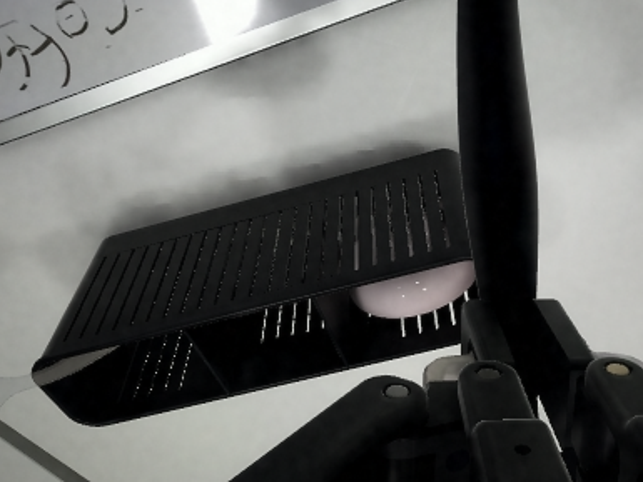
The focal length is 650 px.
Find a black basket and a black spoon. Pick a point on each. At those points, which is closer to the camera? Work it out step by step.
Black basket: pixel (291, 225), depth ≈ 38.7 cm
Black spoon: pixel (508, 271), depth ≈ 16.8 cm
Comparison: 16.8 < 38.7
Closer to the camera: black spoon
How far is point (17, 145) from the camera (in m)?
0.391
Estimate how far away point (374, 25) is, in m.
0.359
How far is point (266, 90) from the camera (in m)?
0.379
